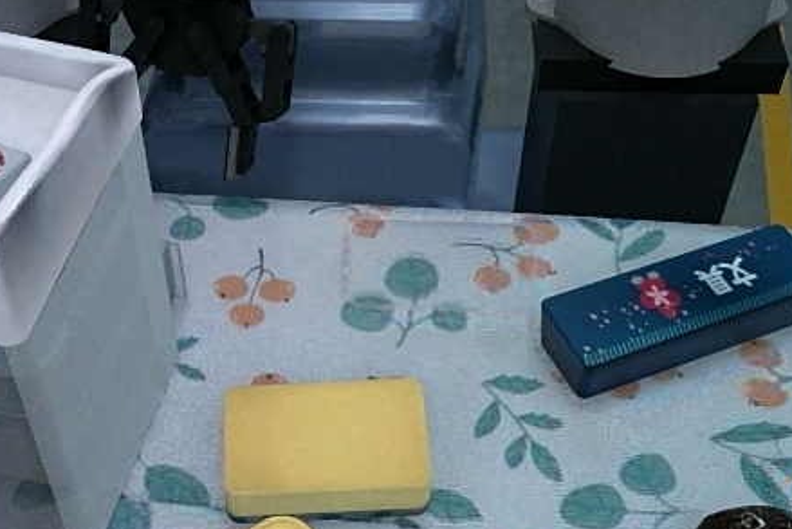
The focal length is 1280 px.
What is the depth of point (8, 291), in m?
0.513
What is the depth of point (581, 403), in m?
0.741
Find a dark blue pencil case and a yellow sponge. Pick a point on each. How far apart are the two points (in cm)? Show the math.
Dark blue pencil case: pixel (641, 371), depth ≈ 74.1 cm
Yellow sponge: pixel (285, 443), depth ≈ 68.9 cm
Gap in the image plane ≈ 20.7 cm
Depth gap = 74.1 − 68.9 = 5.2 cm
Distance = √(gap in the image plane² + depth gap²) = √(20.7² + 5.2²) = 21.3 cm
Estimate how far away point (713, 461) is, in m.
0.716
